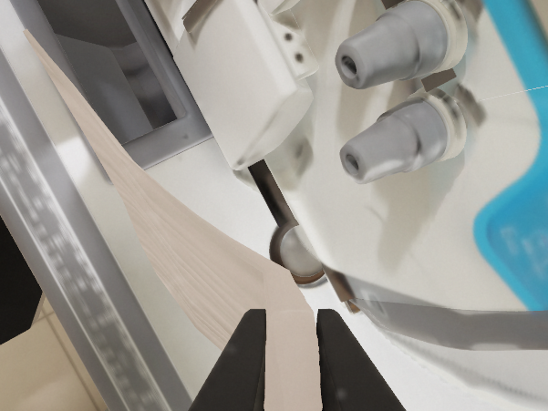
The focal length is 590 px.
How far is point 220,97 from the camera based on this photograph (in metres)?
0.310

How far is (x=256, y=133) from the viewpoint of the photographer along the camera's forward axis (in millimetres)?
294

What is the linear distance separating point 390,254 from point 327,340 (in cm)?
21.8

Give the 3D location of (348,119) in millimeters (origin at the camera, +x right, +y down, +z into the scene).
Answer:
(34, -39, 269)

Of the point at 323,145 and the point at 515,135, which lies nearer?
the point at 515,135

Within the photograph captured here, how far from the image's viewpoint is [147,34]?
0.358 meters

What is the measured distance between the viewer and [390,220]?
0.279 metres

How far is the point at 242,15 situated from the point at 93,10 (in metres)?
0.182

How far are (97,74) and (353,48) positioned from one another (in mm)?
297

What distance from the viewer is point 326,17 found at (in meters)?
0.246

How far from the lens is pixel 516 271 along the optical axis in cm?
22.4

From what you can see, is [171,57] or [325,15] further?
[171,57]

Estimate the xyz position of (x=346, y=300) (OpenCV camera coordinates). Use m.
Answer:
(0.045, 0.060, 0.367)

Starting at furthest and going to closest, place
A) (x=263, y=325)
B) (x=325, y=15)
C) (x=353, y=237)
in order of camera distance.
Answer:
(x=353, y=237)
(x=325, y=15)
(x=263, y=325)

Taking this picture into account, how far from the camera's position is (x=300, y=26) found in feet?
0.876

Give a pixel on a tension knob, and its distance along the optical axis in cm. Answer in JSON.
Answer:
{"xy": [377, 57], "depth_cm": 17.7}

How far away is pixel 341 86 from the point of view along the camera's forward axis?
26.1 cm
